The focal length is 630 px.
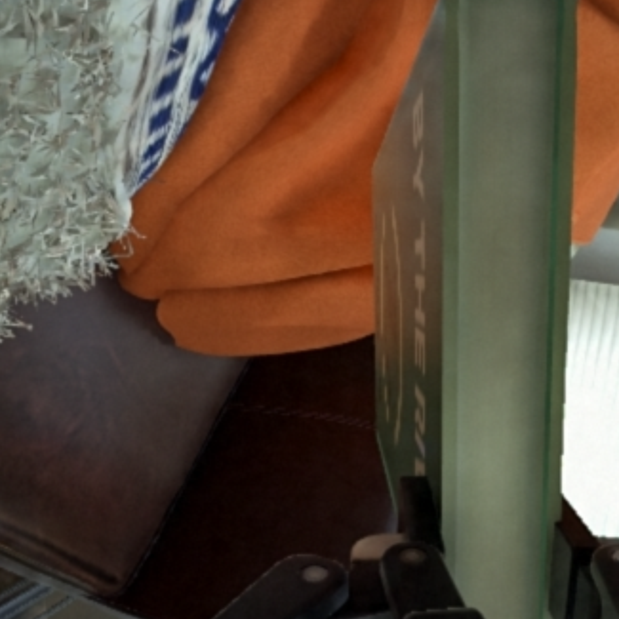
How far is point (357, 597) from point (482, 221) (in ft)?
0.253

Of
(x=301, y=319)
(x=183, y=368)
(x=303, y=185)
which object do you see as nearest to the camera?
(x=303, y=185)

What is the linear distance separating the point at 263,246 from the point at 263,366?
295 mm

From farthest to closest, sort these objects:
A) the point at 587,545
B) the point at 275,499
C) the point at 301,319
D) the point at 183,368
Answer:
the point at 275,499, the point at 183,368, the point at 301,319, the point at 587,545

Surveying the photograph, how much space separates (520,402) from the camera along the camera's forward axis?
13.1 centimetres

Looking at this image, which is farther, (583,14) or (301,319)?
(301,319)

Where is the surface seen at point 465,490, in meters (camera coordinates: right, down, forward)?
(0.034, 0.040, 0.133)

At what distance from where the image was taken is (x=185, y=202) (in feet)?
1.416

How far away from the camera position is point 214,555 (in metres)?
0.595

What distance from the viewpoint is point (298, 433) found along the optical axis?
25.57 inches

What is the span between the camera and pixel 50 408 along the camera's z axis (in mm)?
451

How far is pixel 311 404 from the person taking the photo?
66.7 cm

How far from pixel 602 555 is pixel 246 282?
0.368 m

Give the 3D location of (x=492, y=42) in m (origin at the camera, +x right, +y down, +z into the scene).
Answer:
(0.036, -0.051, 0.126)

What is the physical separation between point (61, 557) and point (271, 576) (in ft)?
1.511

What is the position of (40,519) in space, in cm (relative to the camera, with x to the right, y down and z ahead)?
(-19.8, 15.6, 47.0)

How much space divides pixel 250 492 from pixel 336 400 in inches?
5.08

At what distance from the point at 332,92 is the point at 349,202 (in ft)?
0.281

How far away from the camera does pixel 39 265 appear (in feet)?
1.147

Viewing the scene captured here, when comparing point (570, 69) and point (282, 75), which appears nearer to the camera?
point (570, 69)

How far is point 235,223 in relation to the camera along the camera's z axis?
1.429 ft

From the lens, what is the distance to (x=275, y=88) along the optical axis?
0.390m
